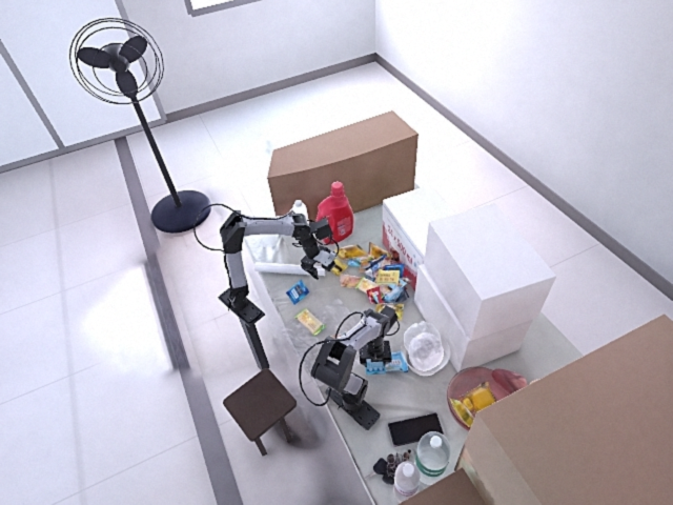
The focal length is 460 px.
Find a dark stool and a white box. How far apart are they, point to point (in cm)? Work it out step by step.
Dark stool: pixel (256, 405), depth ≈ 184.5 cm
White box: pixel (471, 250), depth ≈ 143.3 cm
Gap in the image plane ≈ 96.6 cm
Depth gap = 184.5 − 143.3 = 41.2 cm
Distance = √(gap in the image plane² + depth gap²) = √(96.6² + 41.2²) = 105.0 cm
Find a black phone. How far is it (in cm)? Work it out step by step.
Pixel: (401, 437)
Edge pixels: (391, 435), (440, 423)
Apparent span = √((440 − 391)² + (435 − 423)²) = 50 px
Real span ≈ 16.8 cm
Distance = focal length × real span ÷ apparent span = 460 × 16.8 ÷ 50 = 154.6 cm
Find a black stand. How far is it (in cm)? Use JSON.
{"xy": [170, 219], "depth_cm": 298.1}
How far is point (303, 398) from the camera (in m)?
2.163
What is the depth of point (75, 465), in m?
2.024
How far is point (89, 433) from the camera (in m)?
2.114
